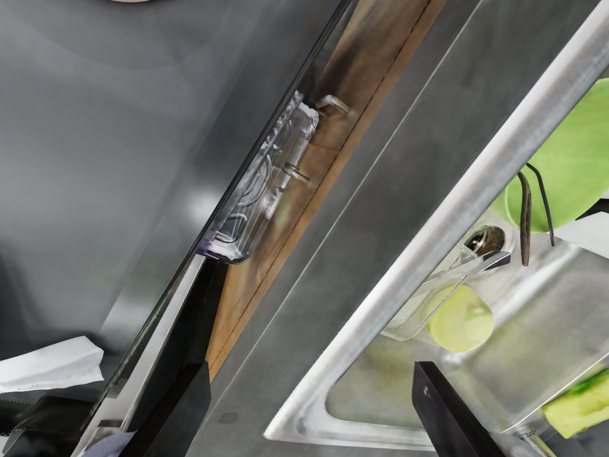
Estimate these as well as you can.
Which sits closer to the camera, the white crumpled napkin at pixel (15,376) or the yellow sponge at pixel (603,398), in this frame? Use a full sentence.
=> Out of the white crumpled napkin at pixel (15,376) and the yellow sponge at pixel (603,398), closest to the camera is the white crumpled napkin.
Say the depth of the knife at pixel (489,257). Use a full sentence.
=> From the viewpoint of this photo, the knife at pixel (489,257) is 299mm away.
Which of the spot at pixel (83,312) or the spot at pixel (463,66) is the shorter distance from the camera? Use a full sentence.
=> Comparing the spot at pixel (83,312) and the spot at pixel (463,66), the smaller distance from the camera belongs to the spot at pixel (463,66).
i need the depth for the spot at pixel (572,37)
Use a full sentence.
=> Relative to the camera, the spot at pixel (572,37) sits at a depth of 114mm.
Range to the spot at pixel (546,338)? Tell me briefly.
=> The spot at pixel (546,338) sits 337mm from the camera.
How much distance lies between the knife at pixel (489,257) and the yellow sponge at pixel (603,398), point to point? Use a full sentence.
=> The direct distance between the knife at pixel (489,257) and the yellow sponge at pixel (603,398) works out to 241mm.
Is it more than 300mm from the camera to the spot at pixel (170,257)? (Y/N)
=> N
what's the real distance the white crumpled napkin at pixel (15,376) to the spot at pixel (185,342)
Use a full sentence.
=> Taking depth into account, the white crumpled napkin at pixel (15,376) and the spot at pixel (185,342) are 337mm apart.
